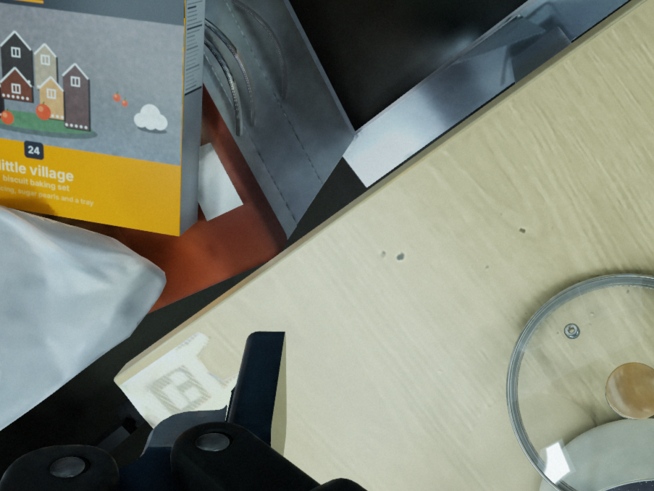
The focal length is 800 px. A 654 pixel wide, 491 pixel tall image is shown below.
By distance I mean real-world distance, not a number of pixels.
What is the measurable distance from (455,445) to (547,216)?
0.686ft

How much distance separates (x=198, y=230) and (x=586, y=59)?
44.3 cm

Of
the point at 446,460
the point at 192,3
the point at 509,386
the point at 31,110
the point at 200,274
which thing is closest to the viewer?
the point at 509,386

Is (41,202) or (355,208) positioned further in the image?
(41,202)

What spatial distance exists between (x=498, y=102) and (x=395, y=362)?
0.720 feet

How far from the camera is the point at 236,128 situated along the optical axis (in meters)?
0.853

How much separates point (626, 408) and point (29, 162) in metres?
0.589

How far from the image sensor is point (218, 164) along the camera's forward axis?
797mm

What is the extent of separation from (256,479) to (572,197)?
503mm

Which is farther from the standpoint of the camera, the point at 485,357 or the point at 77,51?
the point at 77,51

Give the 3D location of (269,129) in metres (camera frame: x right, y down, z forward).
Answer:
(-0.068, -0.138, 0.955)

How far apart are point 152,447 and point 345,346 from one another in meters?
0.528

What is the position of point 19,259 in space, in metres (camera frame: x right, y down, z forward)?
(-0.289, 0.013, 0.757)

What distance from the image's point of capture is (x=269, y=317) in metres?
0.646

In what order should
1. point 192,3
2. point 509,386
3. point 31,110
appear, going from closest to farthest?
1. point 509,386
2. point 192,3
3. point 31,110

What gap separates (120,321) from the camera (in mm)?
775

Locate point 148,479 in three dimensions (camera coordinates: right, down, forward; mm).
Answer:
(-25, 32, 111)

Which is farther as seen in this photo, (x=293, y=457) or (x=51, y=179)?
(x=51, y=179)

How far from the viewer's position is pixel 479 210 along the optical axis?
0.582m

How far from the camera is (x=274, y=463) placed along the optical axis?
0.345ft

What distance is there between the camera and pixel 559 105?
1.789 ft

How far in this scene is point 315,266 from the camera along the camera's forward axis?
62.2 centimetres

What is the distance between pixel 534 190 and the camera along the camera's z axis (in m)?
0.569
